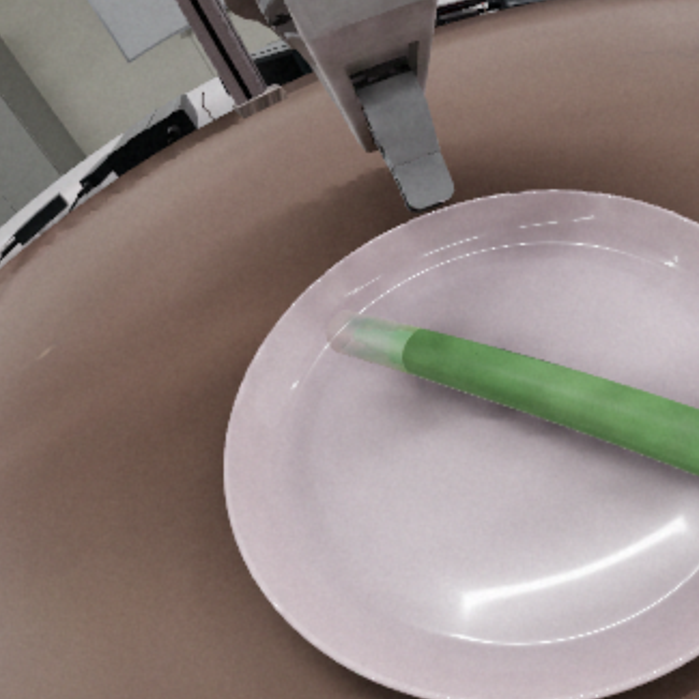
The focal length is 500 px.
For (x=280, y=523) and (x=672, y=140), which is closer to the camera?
(x=280, y=523)

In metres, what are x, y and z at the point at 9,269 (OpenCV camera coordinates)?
(-0.548, -0.151, 0.686)

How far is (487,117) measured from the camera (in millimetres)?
320

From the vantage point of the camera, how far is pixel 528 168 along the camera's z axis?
0.25m

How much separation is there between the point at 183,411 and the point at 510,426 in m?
0.14

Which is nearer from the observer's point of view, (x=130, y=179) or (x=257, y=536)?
(x=257, y=536)

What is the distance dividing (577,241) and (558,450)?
0.10 metres

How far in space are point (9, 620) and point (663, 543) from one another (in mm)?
263

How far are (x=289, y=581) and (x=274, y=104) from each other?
0.60 metres

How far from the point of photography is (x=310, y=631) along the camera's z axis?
102 mm

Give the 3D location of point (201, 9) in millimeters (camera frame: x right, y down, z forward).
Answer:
(-179, -423, 504)

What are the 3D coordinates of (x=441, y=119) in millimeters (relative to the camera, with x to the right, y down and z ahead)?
(66, -173, 344)

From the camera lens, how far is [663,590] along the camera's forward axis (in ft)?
0.30

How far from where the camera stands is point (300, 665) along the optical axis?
0.12m

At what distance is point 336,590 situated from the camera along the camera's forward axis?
125mm

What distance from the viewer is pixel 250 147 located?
485mm

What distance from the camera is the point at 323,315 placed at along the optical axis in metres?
0.20

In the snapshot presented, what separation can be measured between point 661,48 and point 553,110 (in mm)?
189

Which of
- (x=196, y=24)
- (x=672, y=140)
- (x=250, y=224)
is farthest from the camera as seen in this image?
(x=196, y=24)

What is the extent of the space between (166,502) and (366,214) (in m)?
0.18

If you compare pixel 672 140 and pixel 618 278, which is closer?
pixel 618 278

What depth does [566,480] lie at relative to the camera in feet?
0.40

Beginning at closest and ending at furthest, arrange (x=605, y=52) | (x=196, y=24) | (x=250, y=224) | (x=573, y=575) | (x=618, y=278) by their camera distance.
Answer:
(x=573, y=575), (x=618, y=278), (x=250, y=224), (x=605, y=52), (x=196, y=24)
